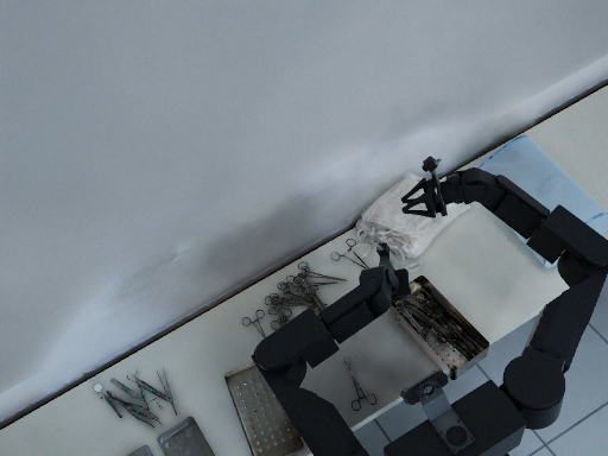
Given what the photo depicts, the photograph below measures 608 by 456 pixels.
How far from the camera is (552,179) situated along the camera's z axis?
76.87 inches

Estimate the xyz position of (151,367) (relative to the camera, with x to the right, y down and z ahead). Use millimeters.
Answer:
(-406, 372, 1936)

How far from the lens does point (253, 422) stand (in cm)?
180.9

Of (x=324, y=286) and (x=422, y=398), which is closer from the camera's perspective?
(x=422, y=398)

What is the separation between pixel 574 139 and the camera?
2.199 meters

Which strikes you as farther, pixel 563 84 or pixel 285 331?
pixel 563 84

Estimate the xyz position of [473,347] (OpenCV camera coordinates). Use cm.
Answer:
(42.8, 30.2, 184.0)

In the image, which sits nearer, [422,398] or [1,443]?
[422,398]

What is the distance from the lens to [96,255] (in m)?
1.680

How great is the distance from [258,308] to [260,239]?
0.632ft

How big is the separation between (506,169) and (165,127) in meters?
0.988

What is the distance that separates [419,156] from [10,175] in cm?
114.3

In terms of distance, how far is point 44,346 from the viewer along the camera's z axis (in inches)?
70.95

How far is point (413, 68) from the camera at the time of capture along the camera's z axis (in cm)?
181.5

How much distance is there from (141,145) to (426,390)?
766 mm

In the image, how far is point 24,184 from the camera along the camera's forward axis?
143.5cm

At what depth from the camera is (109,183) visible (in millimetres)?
1549
